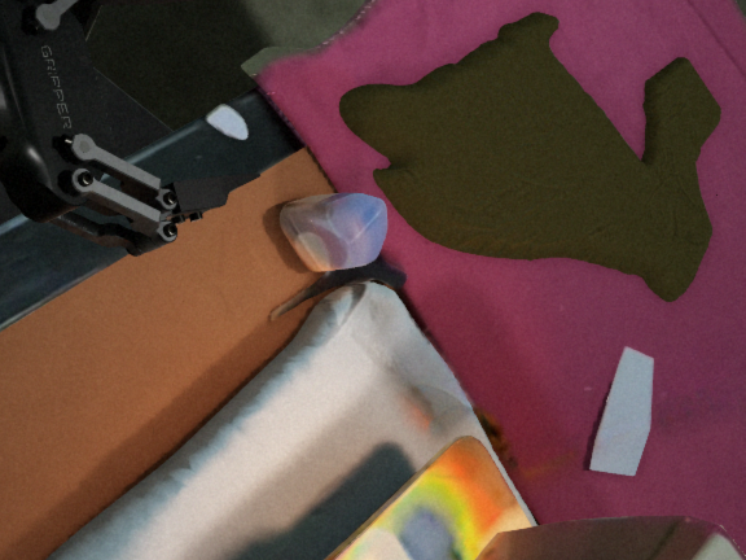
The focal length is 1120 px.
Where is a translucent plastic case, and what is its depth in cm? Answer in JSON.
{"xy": [323, 261], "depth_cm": 77.1}
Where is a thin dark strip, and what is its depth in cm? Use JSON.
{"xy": [329, 279], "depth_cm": 79.2}
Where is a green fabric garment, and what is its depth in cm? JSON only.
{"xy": [542, 141], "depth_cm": 92.9}
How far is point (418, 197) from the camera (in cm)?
84.3
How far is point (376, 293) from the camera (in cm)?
78.7
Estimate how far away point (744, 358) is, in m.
1.01
